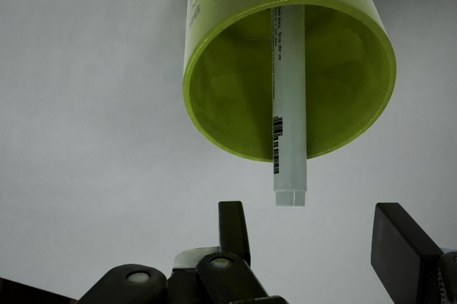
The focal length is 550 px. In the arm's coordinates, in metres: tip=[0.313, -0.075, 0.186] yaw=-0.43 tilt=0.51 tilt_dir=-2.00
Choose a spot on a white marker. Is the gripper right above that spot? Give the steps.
White marker: at (285, 133)
Where the gripper would land: (276, 39)
Error right in the image: about 0.003 m
Error up in the image: about -0.024 m
Image right, in the arm's axes = (cos(yaw), sin(yaw)) = (cos(-0.43), sin(-0.43)) = (0.909, -0.417)
Image up, in the arm's axes = (-sin(yaw), cos(yaw)) = (0.417, 0.909)
Move = error right * image right + error up * image up = 0.003 * (0.909, -0.417) + (-0.024) * (0.417, 0.909) = (-0.007, -0.023) m
Goal = tip + move = (0.313, -0.075) + (-0.007, -0.023) = (0.306, -0.098) m
Distance to move = sqrt((-0.007)^2 + (-0.023)^2) = 0.024 m
Lined up (within 0.02 m)? 0.024 >= 0.02, so no
